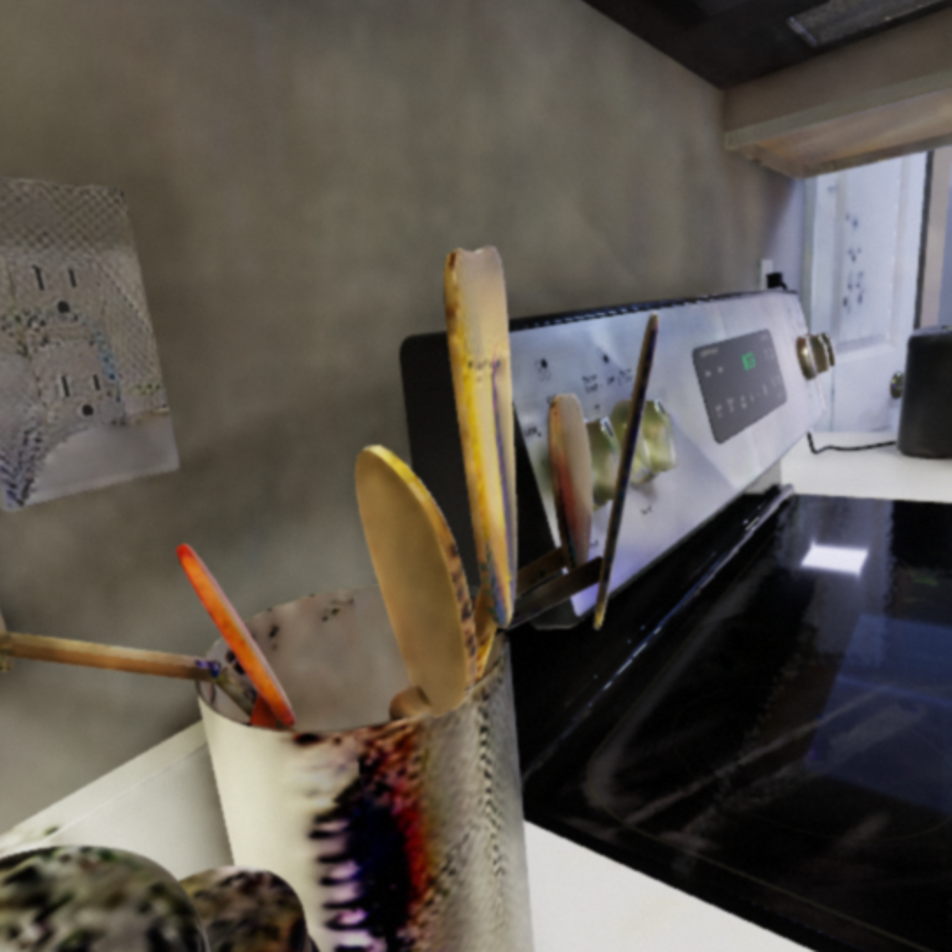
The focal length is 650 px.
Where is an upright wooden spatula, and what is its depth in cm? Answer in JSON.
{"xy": [491, 412], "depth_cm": 19.0}
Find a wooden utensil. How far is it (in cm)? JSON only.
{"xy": [424, 613], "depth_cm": 14.1}
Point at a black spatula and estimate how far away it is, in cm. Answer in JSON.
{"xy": [551, 597], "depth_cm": 25.3}
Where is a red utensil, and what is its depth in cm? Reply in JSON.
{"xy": [238, 639], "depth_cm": 19.5}
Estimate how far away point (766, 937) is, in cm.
28.7
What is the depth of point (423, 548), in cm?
12.4
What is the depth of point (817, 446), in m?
1.17
